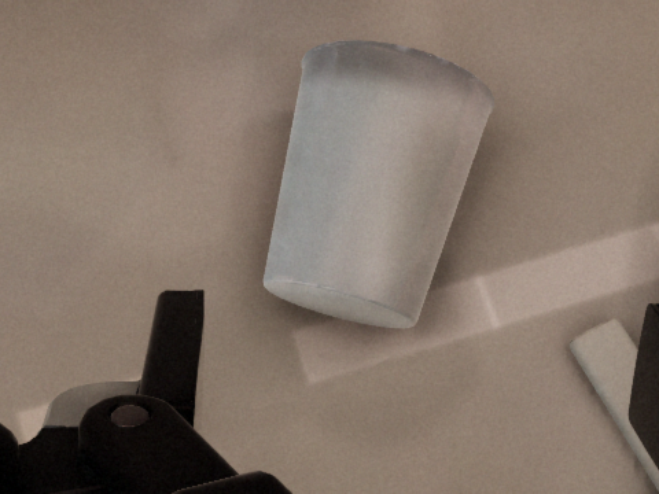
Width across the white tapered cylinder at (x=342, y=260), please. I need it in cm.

3.8cm wide.

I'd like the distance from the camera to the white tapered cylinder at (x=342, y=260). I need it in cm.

Approximately 21.0cm.

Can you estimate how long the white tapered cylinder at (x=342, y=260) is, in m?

0.060m, roughly.

